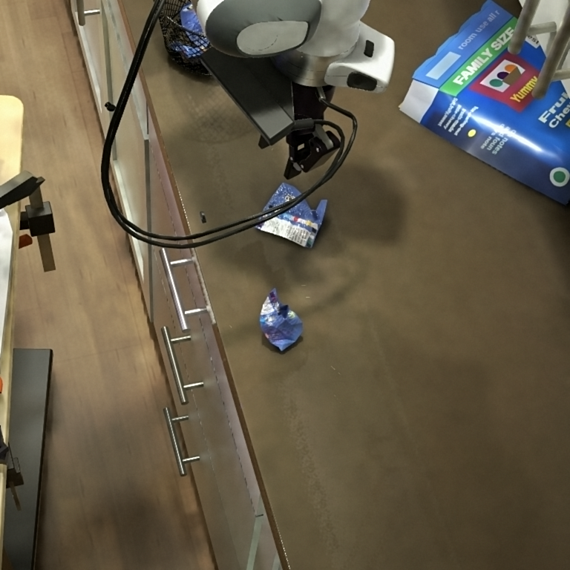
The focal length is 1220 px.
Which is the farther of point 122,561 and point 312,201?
point 122,561

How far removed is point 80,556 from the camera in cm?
222.3

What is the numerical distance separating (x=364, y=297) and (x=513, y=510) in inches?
12.16

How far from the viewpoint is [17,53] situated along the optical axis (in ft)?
9.109

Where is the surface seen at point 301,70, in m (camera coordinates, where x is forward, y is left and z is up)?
(1.243, -0.017, 0.217)

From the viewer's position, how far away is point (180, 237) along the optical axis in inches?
49.42

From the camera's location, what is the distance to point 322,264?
1.503m

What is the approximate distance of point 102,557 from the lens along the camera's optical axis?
2225 millimetres

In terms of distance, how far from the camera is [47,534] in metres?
2.238

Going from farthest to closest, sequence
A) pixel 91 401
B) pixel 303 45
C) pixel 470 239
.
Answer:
1. pixel 91 401
2. pixel 470 239
3. pixel 303 45

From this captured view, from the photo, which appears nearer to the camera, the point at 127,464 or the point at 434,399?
the point at 434,399

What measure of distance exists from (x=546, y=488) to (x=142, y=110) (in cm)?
83.4

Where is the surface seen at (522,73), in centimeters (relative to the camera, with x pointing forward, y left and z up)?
(162.0, -31.5, 27.9)

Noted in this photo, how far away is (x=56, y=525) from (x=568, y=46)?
4.913 feet

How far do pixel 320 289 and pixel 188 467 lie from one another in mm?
932

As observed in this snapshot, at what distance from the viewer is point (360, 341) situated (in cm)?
145.5

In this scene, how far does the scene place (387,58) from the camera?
4.162 feet

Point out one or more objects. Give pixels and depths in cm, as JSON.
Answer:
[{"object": "blue wrapper", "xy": [277, 323], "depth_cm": 141.3}, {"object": "black mesh basket", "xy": [179, 26], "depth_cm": 152.5}]
